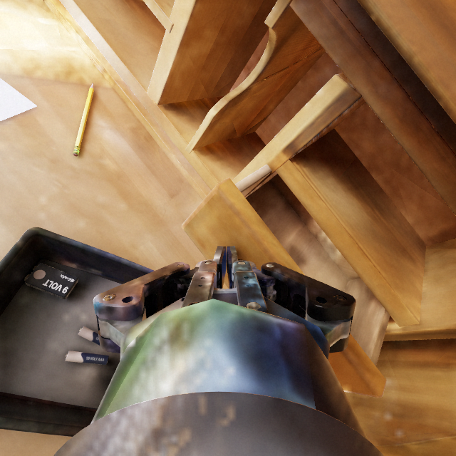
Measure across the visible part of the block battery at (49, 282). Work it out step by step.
Real span ≈ 2.9 cm
Opposite edges: (46, 292), (55, 268)
Span in pixels = √((55 - 46)² + (292 - 268)²) = 26 px
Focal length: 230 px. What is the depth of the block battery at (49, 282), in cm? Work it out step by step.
Depth = focal length · real span / span in pixels = 230 · 2.9 / 26 = 25.7 cm
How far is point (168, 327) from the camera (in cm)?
6.3
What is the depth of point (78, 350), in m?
0.274
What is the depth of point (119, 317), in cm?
10.8
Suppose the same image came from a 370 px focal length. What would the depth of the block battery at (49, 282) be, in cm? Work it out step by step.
Depth = focal length · real span / span in pixels = 370 · 2.9 / 26 = 41.3 cm
